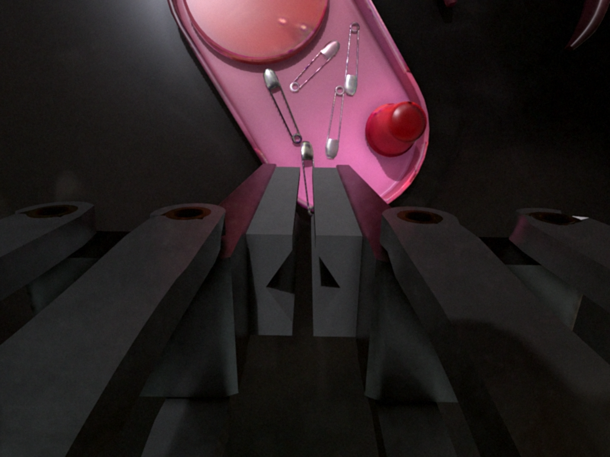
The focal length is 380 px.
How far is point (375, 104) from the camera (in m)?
0.15
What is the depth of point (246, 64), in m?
0.14
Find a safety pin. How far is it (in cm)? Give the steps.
Location: (331, 46)
Endpoints: (290, 89), (338, 41)
Apparent size = sqrt((338 - 290)^2 + (89 - 41)^2) = 68 px
Real size: about 2.6 cm
Depth = focal length * real size / apparent size = 380 * 2.6 / 68 = 14.5 cm
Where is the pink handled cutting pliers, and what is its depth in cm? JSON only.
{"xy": [587, 21], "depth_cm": 14.8}
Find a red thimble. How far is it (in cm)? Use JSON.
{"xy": [392, 123], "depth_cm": 12.9}
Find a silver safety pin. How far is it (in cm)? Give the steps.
Location: (273, 84)
Endpoints: (266, 69), (300, 142)
Apparent size = sqrt((300 - 266)^2 + (142 - 69)^2) = 81 px
Real size: about 3.0 cm
Depth = focal length * real size / apparent size = 380 * 3.0 / 81 = 14.1 cm
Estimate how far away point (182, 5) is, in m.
0.14
